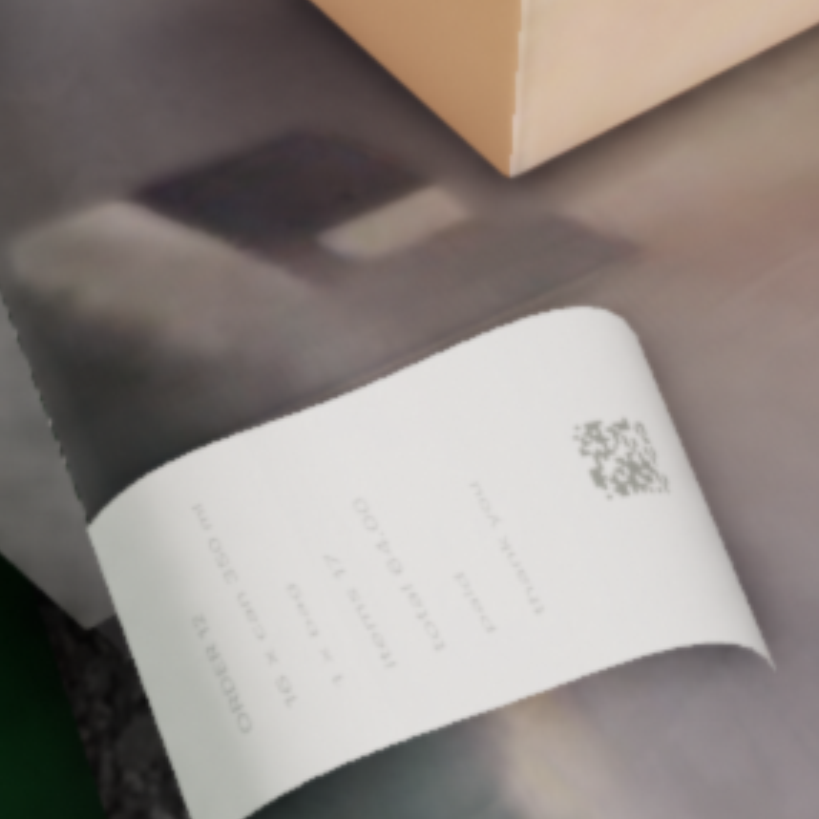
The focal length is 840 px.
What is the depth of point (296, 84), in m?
0.28
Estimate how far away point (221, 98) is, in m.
0.28
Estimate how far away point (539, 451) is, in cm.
16.8
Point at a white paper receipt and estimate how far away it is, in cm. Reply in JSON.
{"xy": [442, 582], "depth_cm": 15.1}
